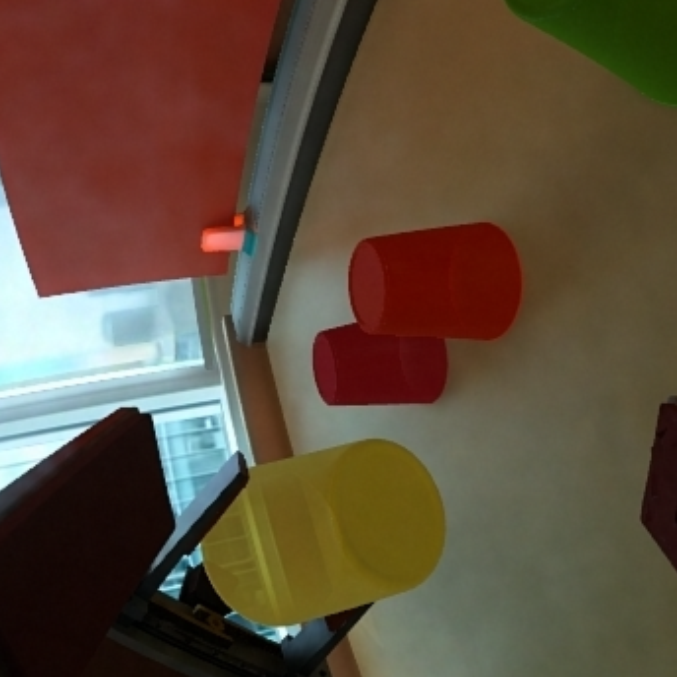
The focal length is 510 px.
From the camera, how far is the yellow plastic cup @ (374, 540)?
Approximately 157 millimetres
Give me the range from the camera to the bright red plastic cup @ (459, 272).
Approximately 272 millimetres
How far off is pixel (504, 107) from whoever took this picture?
Approximately 279 millimetres
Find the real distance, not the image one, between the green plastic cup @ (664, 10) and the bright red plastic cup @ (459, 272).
Approximately 172 millimetres
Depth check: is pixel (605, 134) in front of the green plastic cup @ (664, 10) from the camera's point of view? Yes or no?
No
